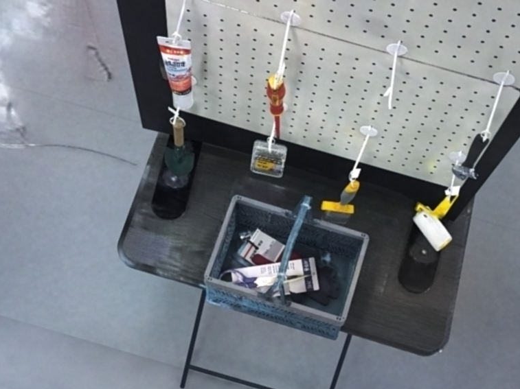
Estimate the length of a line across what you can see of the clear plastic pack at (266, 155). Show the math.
Physical size ≈ 6.4 cm
Opposite edges: (252, 153), (285, 158)
Size in the image = √((285 − 252)² + (158 − 153)²) = 33 px
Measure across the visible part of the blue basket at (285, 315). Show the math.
Physical size ≈ 29.9 cm
Opposite edges: (217, 237), (357, 279)
Size in the image = √((357 − 217)² + (279 − 237)²) = 146 px
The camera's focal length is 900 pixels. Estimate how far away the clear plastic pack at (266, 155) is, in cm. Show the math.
Distance = focal length × physical size / size in the image = 900 × 6.4 / 33 = 174.5 cm
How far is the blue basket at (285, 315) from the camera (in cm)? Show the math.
Distance = focal length × physical size / size in the image = 900 × 29.9 / 146 = 184.3 cm
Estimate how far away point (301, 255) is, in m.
1.976
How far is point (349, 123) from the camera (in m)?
1.677
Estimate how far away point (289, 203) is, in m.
2.046
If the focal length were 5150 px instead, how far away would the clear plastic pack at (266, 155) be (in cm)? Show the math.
Distance = focal length × physical size / size in the image = 5150 × 6.4 / 33 = 998.8 cm
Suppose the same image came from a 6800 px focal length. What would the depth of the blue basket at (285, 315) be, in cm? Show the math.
Distance = focal length × physical size / size in the image = 6800 × 29.9 / 146 = 1392.6 cm
